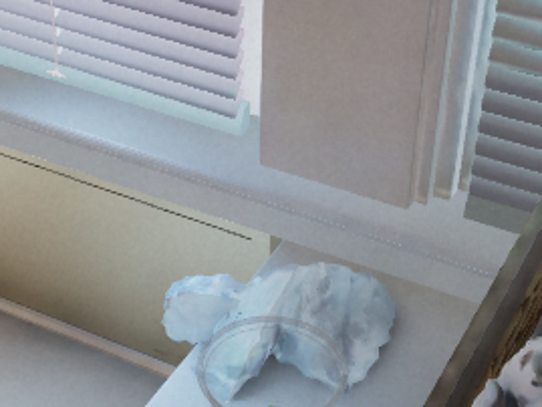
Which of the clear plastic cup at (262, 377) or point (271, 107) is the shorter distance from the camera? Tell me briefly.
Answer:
The clear plastic cup at (262, 377) is closer.
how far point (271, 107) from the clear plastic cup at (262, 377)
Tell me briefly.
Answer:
Estimated: 24cm.
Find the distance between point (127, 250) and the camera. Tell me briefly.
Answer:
Looks like 112cm.
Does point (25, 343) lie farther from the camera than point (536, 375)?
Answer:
yes
